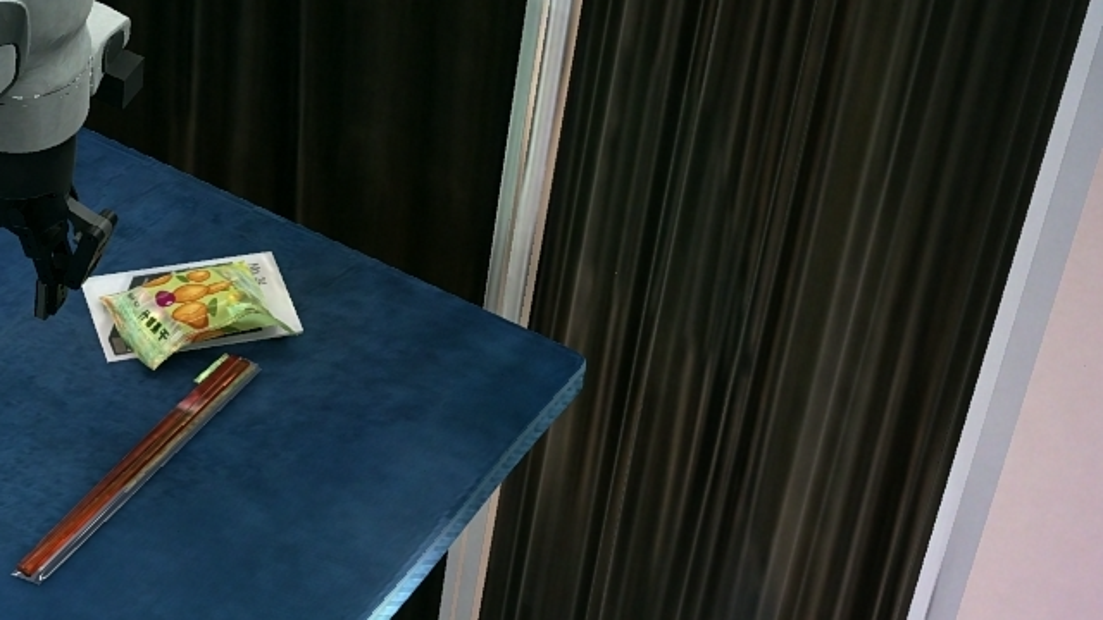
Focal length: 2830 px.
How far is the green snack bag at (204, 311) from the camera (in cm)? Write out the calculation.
Actual size ≈ 10.6 cm
Edges: (119, 332), (265, 297)
Size in pixels = √((265 − 119)² + (332 − 297)²) = 150 px
Distance from the camera = focal length × actual size ÷ size in pixels = 2830 × 10.6 ÷ 150 = 200.0 cm
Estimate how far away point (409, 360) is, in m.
1.96
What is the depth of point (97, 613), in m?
1.75
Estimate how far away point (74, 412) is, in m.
1.88
